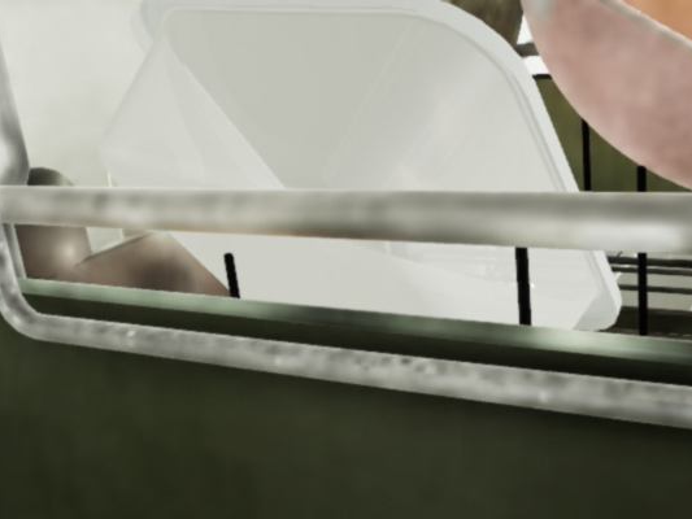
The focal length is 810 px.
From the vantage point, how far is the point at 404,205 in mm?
90

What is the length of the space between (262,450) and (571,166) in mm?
279

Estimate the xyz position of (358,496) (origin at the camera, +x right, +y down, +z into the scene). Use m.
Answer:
(0.002, 0.032, 0.111)

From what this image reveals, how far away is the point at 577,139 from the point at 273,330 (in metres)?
0.280

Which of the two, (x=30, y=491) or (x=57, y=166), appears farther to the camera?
(x=57, y=166)

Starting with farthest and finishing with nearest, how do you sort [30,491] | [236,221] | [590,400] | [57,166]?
[57,166] → [30,491] → [236,221] → [590,400]

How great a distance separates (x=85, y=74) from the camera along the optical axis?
35.1cm

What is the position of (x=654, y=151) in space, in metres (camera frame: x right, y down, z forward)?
(0.081, -0.029, 0.213)

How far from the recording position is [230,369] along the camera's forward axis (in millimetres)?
116

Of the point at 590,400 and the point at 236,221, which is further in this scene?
the point at 236,221

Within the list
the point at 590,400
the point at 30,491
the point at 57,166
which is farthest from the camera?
the point at 57,166

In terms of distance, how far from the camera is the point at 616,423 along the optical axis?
0.088 meters

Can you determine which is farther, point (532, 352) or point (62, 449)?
point (62, 449)

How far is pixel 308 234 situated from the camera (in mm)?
98

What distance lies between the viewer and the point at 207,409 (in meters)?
0.121

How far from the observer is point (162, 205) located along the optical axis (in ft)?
0.356

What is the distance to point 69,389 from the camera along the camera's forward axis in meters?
0.136

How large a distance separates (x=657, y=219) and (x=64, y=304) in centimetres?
9.2

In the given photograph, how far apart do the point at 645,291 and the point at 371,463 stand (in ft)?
0.534

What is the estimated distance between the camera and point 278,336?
0.109m

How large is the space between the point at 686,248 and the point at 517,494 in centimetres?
3.8

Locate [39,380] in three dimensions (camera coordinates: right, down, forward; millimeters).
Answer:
(-53, 21, 140)

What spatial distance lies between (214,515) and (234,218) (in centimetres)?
5.2
